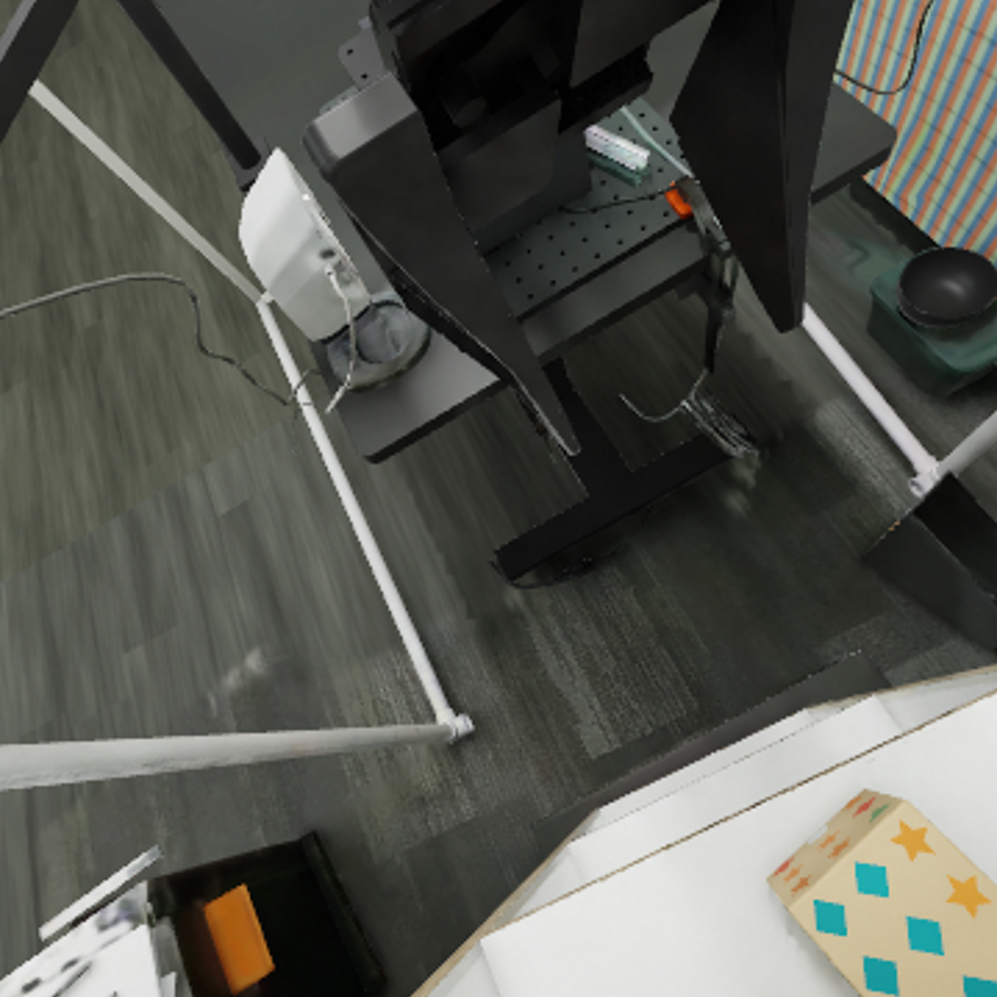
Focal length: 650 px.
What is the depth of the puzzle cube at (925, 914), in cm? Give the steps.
Actual size ≈ 5.7 cm
Edges: (852, 988), (974, 866)
Size in pixels = √((974 - 852)² + (988 - 866)²) = 173 px
Depth = focal length × actual size / size in pixels = 650 × 5.7 / 173 = 21.4 cm
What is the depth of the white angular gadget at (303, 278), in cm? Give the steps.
Actual size ≈ 21.2 cm
Edges: (243, 208), (391, 382)
Size in pixels = √((391 - 243)² + (382 - 208)²) = 228 px
Depth = focal length × actual size / size in pixels = 650 × 21.2 / 228 = 60.4 cm
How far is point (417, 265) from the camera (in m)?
0.148
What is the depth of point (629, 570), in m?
1.413
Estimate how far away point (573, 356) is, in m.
1.642
